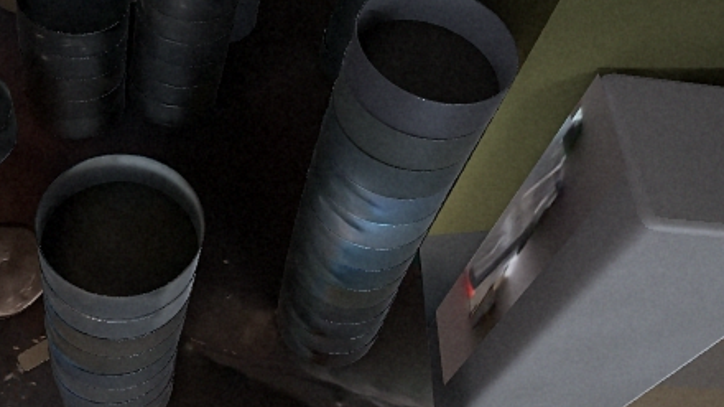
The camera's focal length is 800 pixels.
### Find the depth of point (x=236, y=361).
1.157 metres

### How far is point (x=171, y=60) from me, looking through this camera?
1.223 metres

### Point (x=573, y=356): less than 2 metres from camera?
Yes

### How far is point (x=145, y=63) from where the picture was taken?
1.252 metres

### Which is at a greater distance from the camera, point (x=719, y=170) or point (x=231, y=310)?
Point (x=231, y=310)

